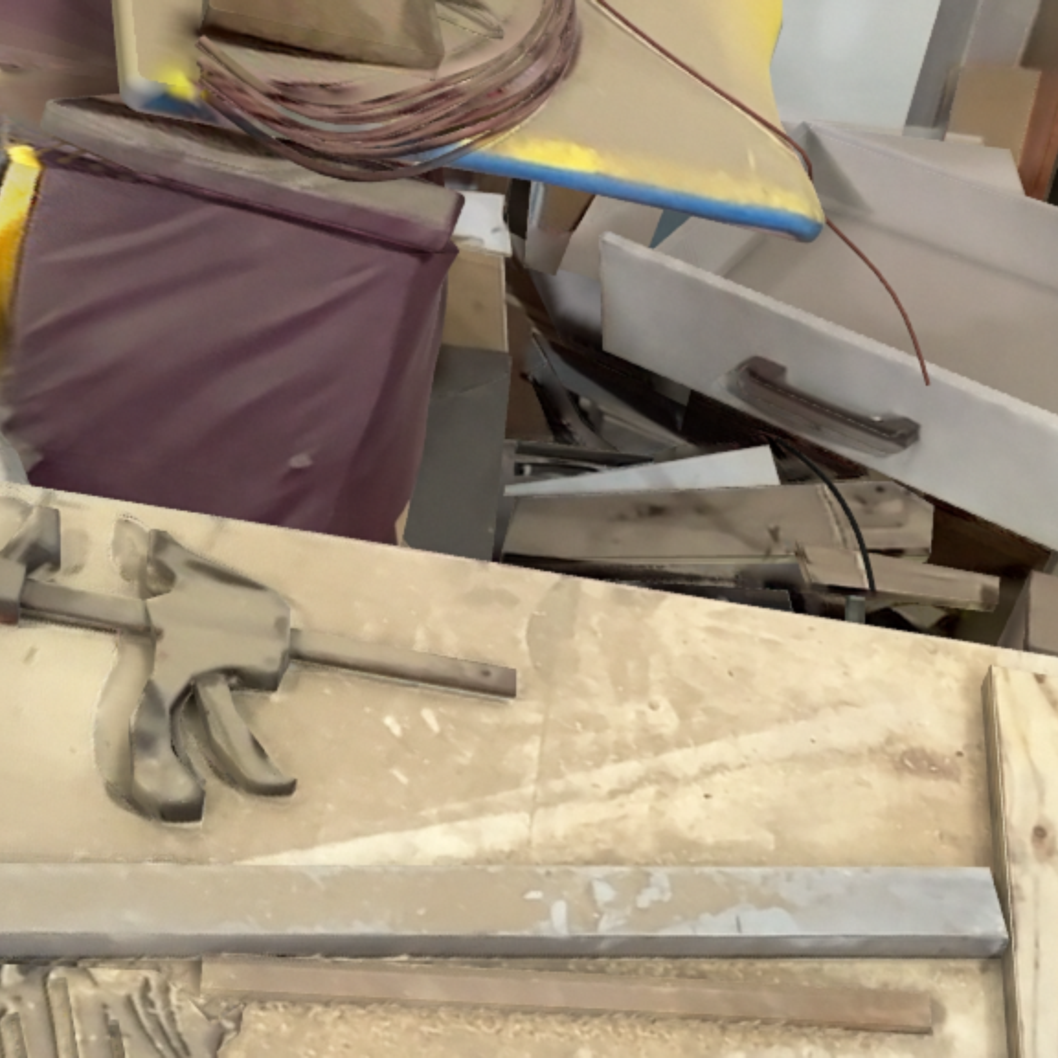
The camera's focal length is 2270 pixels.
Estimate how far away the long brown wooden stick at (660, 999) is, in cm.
117.5
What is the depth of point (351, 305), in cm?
166.2
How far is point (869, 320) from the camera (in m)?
2.414
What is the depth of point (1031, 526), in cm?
218.8
